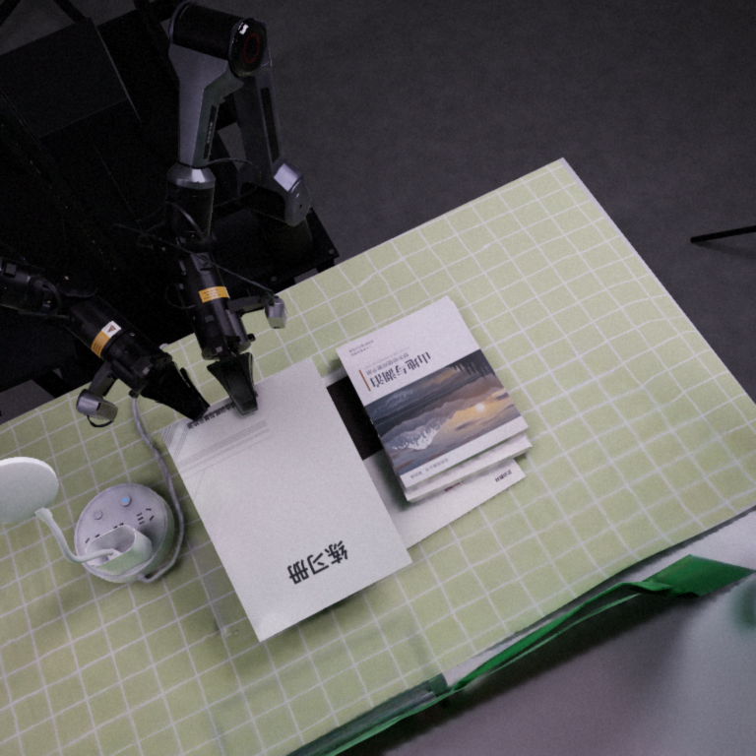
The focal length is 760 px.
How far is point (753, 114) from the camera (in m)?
2.18
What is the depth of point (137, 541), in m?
0.98
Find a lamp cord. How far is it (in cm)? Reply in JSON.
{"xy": [143, 436], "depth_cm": 112.9}
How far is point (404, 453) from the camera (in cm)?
103.6
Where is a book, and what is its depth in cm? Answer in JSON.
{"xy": [444, 425], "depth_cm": 104.6}
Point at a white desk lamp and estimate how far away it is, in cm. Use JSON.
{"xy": [133, 526], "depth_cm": 104.5}
